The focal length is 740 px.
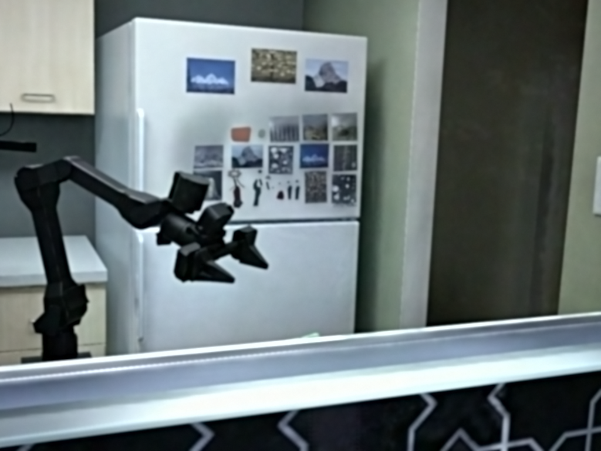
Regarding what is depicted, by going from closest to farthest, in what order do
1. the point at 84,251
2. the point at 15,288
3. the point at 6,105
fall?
the point at 15,288 → the point at 6,105 → the point at 84,251

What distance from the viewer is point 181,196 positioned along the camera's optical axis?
1.333 meters

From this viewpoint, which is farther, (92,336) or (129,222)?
(92,336)

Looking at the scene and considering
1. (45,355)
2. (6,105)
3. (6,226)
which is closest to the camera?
(45,355)

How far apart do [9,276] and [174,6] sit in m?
1.273

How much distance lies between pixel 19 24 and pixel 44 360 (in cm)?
137.3

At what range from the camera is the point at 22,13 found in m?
2.403

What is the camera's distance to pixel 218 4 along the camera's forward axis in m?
2.972

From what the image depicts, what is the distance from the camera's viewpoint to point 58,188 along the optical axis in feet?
4.861

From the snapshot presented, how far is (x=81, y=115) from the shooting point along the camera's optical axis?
2845 millimetres

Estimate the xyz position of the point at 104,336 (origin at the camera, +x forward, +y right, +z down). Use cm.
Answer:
(240.3, -63.5, 35.9)

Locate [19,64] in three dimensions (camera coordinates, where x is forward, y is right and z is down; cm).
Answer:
(242.4, -91.9, -52.5)

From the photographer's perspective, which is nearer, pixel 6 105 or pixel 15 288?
pixel 15 288

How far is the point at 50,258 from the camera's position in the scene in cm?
145.5

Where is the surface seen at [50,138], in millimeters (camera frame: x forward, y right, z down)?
(2817, -950, -329)

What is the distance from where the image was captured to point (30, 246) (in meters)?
2.663

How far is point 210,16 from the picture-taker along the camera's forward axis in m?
2.967

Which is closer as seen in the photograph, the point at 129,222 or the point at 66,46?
the point at 129,222

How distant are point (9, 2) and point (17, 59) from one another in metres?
0.181

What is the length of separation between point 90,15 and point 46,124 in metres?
0.521

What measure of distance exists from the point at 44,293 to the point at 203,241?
38.4 centimetres

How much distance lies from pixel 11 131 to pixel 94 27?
501 millimetres

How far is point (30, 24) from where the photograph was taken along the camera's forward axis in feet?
7.929
